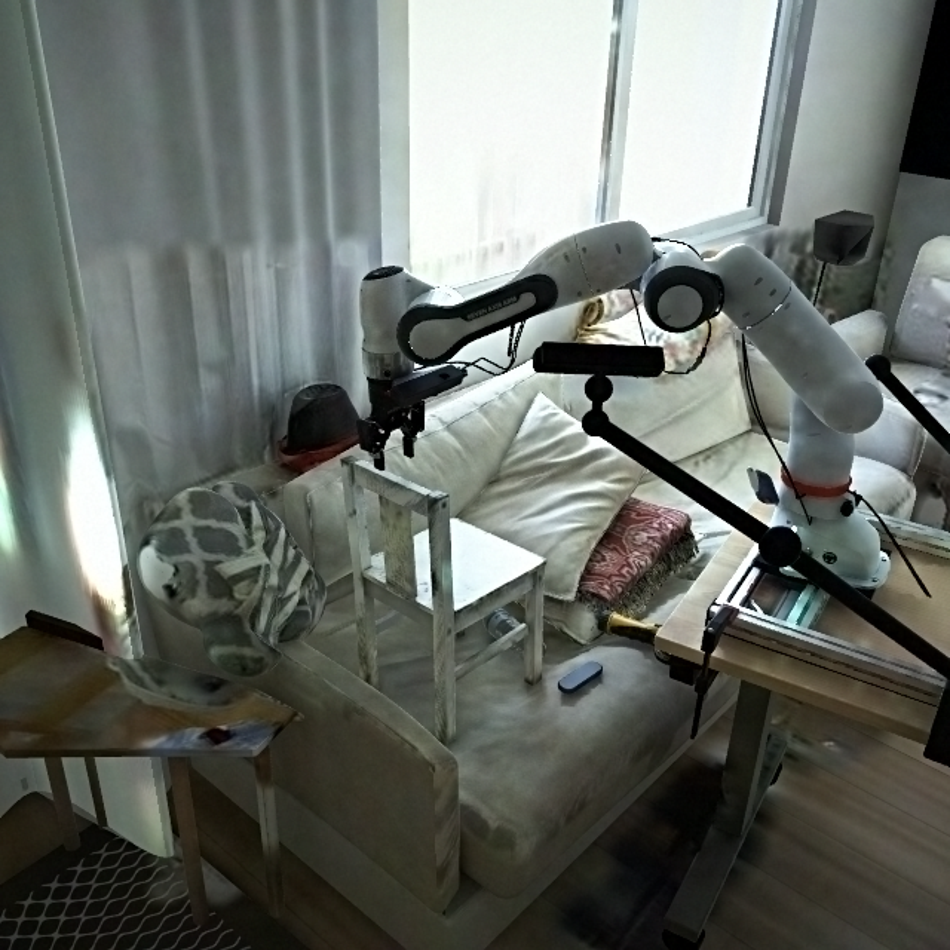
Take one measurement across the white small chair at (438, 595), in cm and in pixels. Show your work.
Physical size ≈ 38.3 cm
Edge pixels: (354, 603), (544, 586)
Apparent size = √((544 − 354)² + (603 − 586)²) = 191 px
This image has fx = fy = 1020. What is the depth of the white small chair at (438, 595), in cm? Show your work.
Distance from the camera = focal length × physical size / apparent size = 1020 × 38.3 / 191 = 204.5 cm
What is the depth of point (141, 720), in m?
1.786
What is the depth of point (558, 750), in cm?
192.2
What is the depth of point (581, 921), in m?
2.088
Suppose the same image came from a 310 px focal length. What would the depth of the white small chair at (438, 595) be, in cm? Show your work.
Distance from the camera = focal length × physical size / apparent size = 310 × 38.3 / 191 = 62.2 cm
